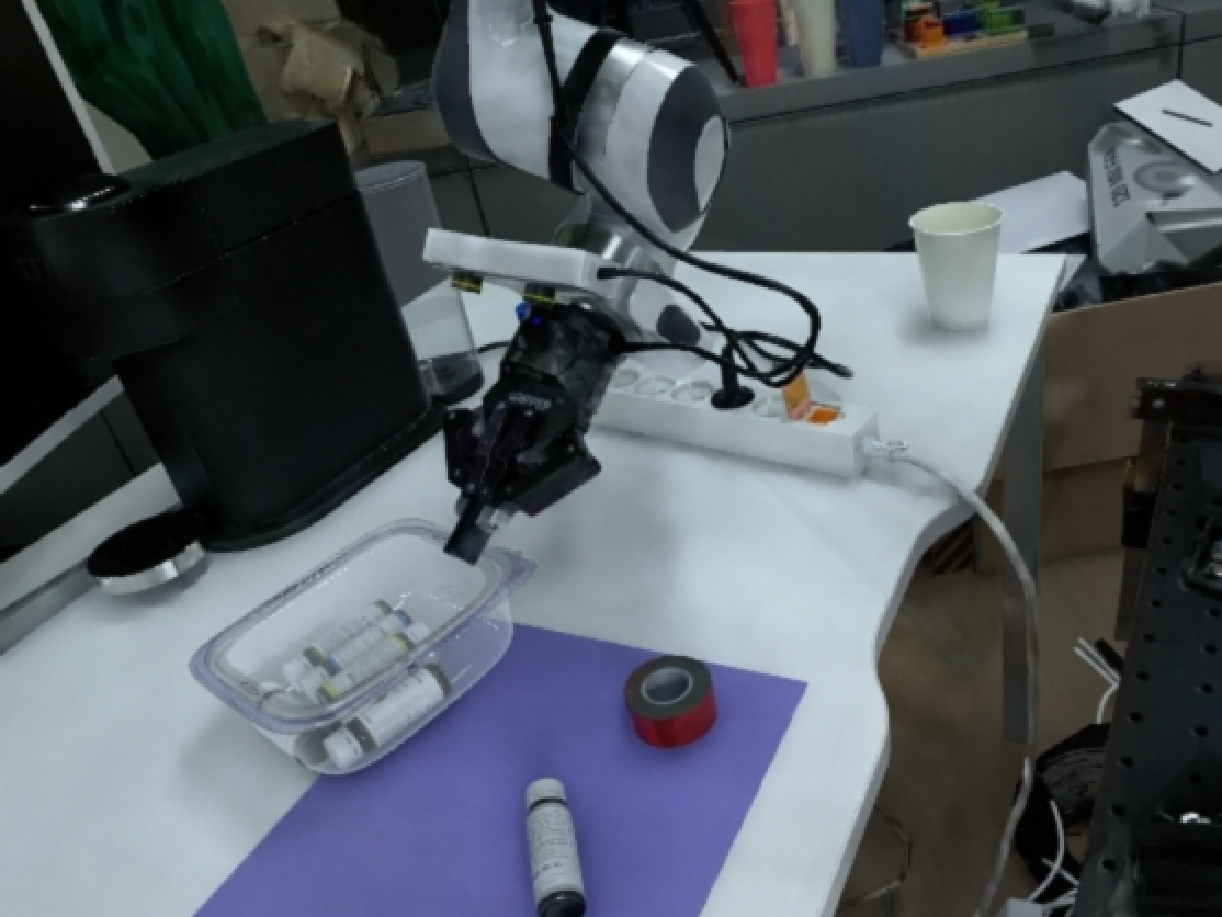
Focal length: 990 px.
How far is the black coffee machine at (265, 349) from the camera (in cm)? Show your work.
Actual span ≈ 31.2 cm
Opposite edges: (154, 160), (352, 497)
Apparent span = √((352 − 154)² + (497 − 160)²) = 391 px
Distance = focal length × actual span / apparent span = 990 × 31.2 / 391 = 79.0 cm
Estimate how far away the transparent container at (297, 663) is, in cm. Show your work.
Actual span ≈ 18.1 cm
Opposite edges: (256, 728), (498, 546)
Apparent span = √((498 − 256)² + (728 − 546)²) = 303 px
Distance = focal length × actual span / apparent span = 990 × 18.1 / 303 = 59.1 cm
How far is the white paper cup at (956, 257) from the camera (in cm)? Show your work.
Actual span ≈ 13.1 cm
Opposite edges: (956, 202), (956, 333)
Apparent span = 333 − 202 = 131 px
Distance = focal length × actual span / apparent span = 990 × 13.1 / 131 = 99.0 cm
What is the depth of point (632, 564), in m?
0.73
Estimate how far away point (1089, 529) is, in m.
1.77
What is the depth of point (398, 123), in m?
1.84
